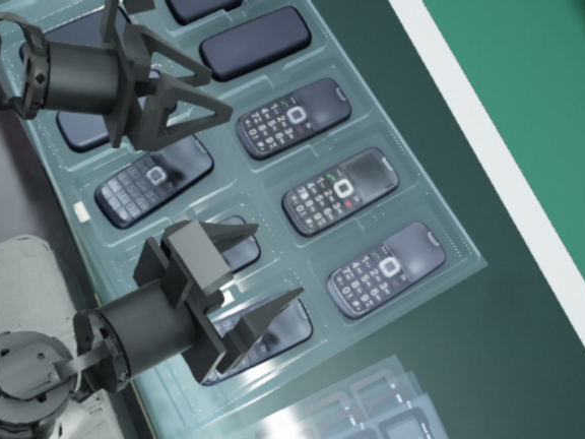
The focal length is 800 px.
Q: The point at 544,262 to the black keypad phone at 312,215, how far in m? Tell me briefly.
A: Just about 0.242 metres.
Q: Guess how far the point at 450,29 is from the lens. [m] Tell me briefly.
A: 0.891 metres or so.
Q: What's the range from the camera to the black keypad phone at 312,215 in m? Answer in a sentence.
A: The camera is 0.790 metres from the black keypad phone at 312,215.
